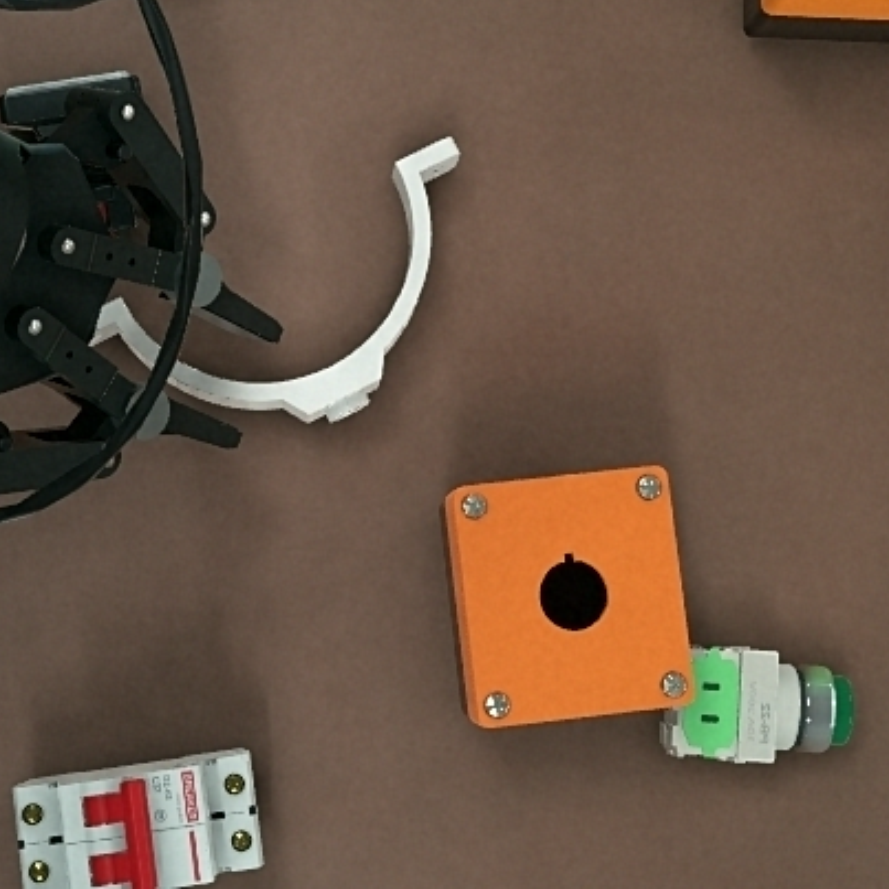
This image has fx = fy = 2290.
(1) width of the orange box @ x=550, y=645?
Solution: 3.1 inches.
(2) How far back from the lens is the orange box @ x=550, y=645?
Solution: 28.9 inches.
